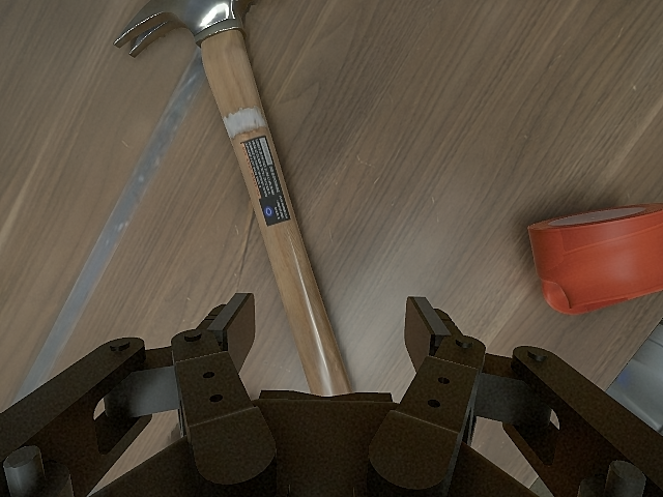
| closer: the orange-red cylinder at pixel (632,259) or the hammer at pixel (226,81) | The orange-red cylinder |
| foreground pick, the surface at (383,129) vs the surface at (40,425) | The surface at (40,425) |
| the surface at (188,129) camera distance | 336mm |
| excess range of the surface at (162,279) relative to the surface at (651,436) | 280mm |
